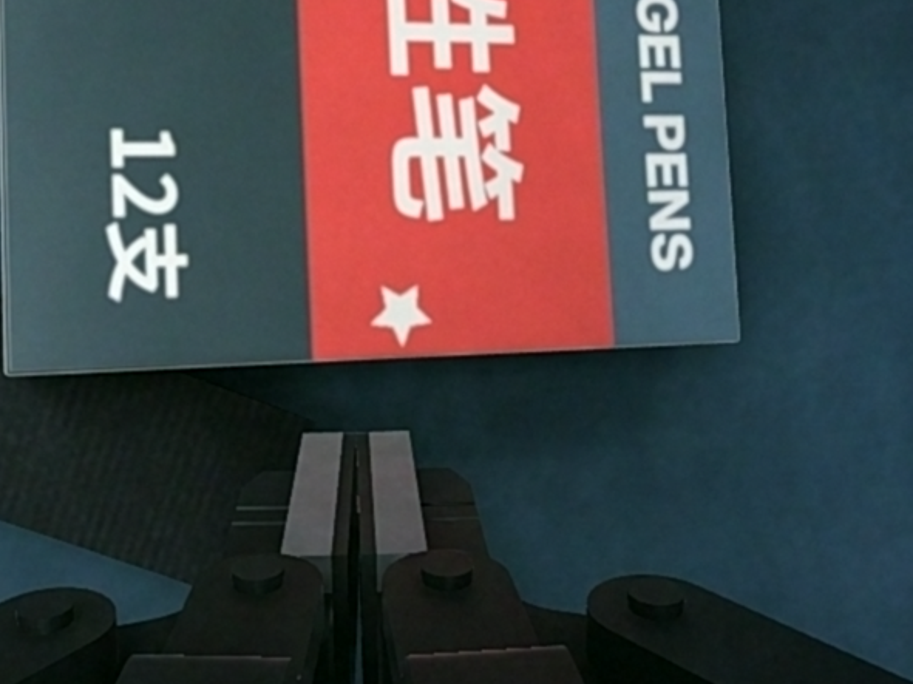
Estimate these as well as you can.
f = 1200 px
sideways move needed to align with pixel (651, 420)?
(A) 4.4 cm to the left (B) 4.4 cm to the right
B
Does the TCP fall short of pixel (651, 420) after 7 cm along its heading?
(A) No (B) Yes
A
